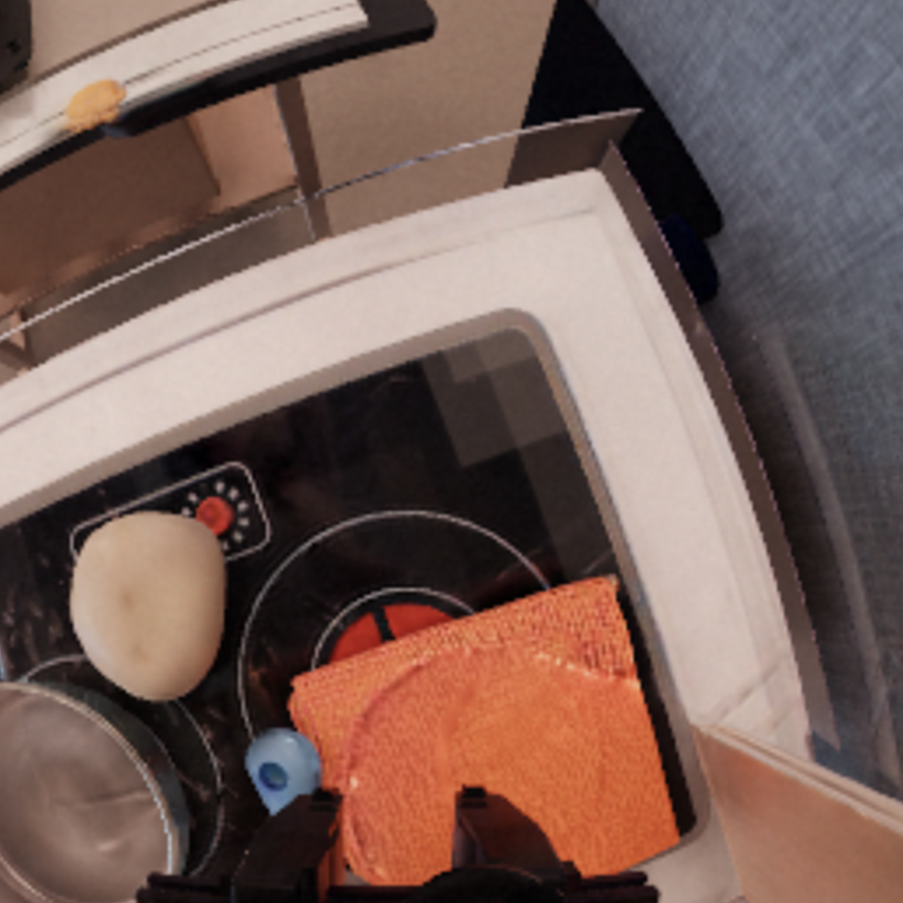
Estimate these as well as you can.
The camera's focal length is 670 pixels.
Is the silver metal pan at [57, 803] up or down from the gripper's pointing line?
Down
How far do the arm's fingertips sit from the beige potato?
3.3 inches
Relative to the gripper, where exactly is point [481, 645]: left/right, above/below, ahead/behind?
Right: 1.0 inches, then up: 1.6 inches, then forward: 1.7 inches
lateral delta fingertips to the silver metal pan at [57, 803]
Left: 4.8 inches
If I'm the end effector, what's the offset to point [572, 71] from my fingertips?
Right: 4.1 inches, then up: 13.9 inches, then forward: 6.0 inches
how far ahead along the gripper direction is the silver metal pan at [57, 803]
2.0 inches
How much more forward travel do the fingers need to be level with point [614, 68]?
4.4 inches
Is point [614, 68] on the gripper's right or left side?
Right
